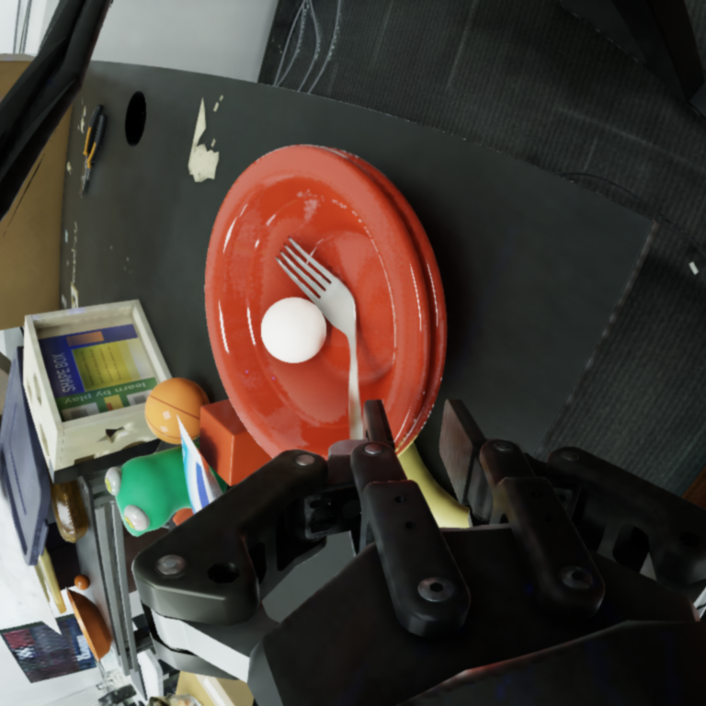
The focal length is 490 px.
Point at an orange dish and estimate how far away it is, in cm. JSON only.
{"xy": [95, 623], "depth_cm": 83.7}
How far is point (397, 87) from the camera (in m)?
1.05
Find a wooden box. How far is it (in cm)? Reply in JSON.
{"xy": [108, 372], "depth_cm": 48.4}
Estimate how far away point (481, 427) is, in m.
0.24
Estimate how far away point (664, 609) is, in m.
0.07
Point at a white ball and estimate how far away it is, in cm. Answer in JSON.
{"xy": [283, 335], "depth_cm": 27.5}
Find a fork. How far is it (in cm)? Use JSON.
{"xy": [346, 311], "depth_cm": 27.8}
